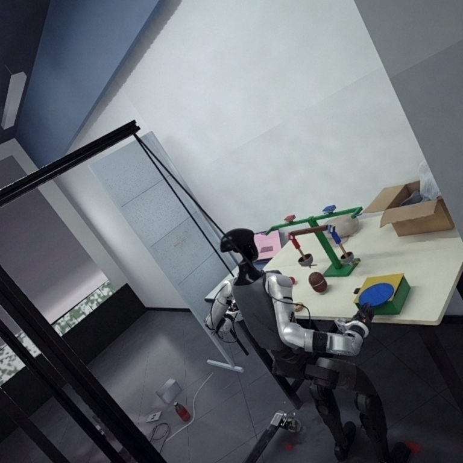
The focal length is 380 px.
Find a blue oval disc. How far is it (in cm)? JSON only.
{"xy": [382, 291], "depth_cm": 133.1}
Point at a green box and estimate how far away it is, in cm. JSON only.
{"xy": [404, 289], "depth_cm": 134.6}
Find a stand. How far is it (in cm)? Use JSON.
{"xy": [333, 268], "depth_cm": 180.5}
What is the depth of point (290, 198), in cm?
248.4
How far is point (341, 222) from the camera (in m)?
2.04
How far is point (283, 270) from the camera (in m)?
2.16
